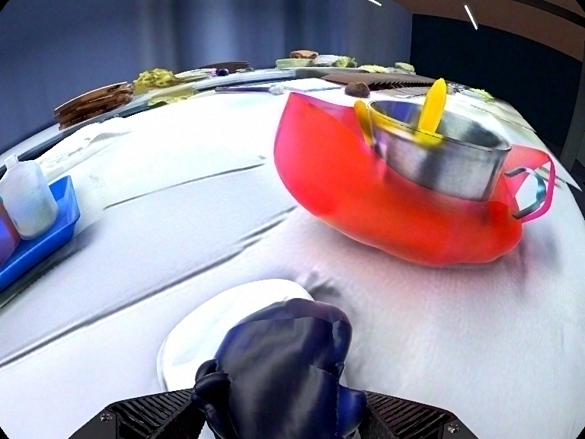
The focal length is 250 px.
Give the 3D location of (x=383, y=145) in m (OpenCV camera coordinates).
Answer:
(0.072, -0.059, 0.180)

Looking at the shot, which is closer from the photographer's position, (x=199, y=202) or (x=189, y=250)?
(x=189, y=250)

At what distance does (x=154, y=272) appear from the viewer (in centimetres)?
19.5

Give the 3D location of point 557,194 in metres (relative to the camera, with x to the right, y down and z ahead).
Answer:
(0.578, -0.054, 0.313)

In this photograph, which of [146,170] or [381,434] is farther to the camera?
[146,170]

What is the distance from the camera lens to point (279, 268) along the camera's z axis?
202 millimetres

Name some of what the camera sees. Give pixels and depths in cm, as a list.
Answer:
- red bag (306, 152): 19.1 cm
- white bottle (36, 209): 21.2 cm
- blue tray (36, 252): 17.4 cm

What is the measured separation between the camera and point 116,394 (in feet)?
0.34

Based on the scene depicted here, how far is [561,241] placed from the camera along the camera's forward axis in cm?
20.8

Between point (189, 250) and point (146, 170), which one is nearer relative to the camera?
point (189, 250)

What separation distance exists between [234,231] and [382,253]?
0.470 feet

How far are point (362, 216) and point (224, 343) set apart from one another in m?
0.13

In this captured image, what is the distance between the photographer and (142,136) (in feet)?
1.74

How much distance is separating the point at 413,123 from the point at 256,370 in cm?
29.0

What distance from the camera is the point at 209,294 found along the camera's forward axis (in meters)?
0.18

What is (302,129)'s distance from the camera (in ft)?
0.64

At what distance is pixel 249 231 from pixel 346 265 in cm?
10.0

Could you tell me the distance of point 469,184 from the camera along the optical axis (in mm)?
150
